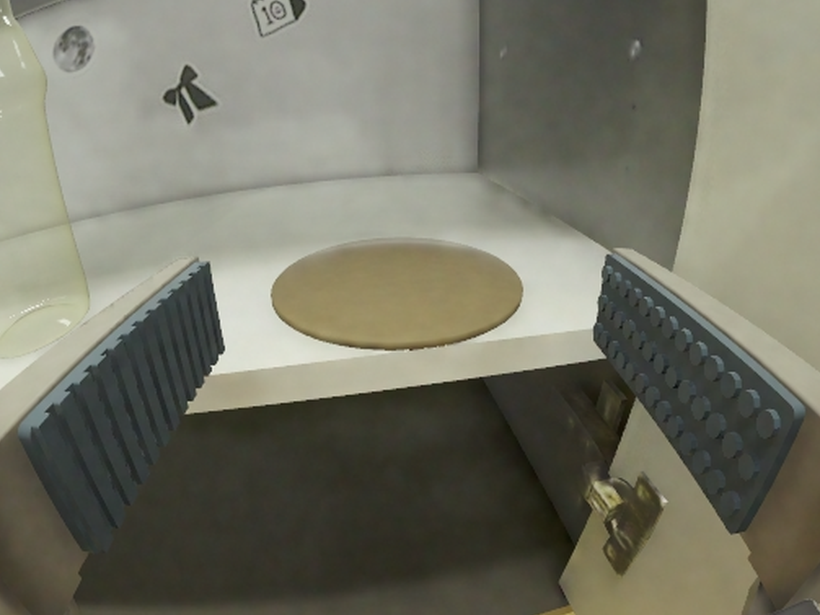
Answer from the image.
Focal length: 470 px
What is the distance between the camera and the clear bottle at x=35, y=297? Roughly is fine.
Approx. 14 cm.
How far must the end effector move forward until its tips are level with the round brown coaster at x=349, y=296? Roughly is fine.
Approx. 7 cm.
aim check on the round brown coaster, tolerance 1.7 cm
No.
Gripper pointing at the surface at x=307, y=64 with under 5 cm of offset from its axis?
No.
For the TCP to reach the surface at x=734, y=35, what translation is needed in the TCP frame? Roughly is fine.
10 cm to the right, 7 cm up, 3 cm forward.
